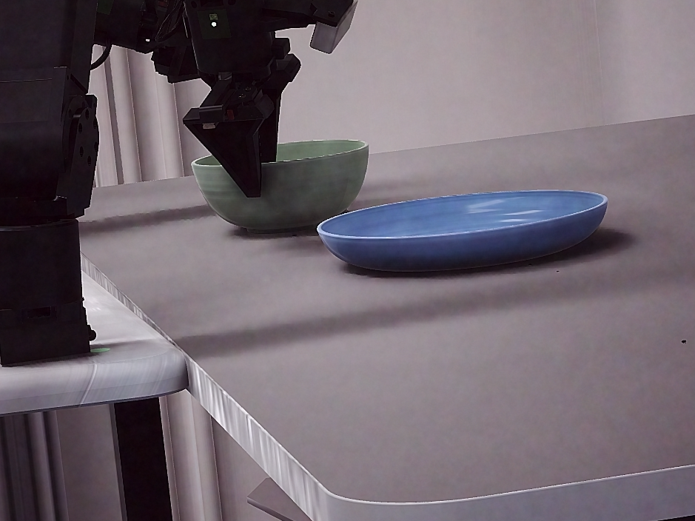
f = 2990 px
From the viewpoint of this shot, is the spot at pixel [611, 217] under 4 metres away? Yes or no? Yes
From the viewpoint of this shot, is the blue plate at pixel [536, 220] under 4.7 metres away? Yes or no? Yes
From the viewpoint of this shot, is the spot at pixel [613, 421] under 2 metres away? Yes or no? Yes
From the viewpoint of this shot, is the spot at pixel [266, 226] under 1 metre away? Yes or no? No
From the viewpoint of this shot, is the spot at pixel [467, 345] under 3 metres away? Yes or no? Yes
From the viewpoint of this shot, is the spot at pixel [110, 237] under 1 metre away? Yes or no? No
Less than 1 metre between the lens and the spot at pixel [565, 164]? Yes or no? No
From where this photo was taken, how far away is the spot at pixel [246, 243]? Around 2.19 metres
